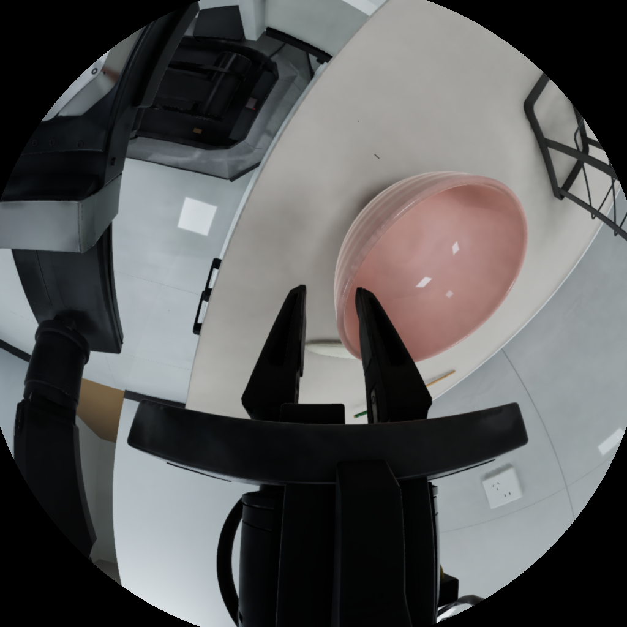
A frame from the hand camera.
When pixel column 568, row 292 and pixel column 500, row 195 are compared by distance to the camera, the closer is pixel column 500, row 195.
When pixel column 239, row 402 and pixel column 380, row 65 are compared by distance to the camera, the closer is pixel column 380, row 65.
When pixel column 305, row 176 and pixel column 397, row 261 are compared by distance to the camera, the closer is pixel column 305, row 176.
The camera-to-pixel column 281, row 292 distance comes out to 190 millimeters.
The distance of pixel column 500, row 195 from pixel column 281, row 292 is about 174 millimeters.
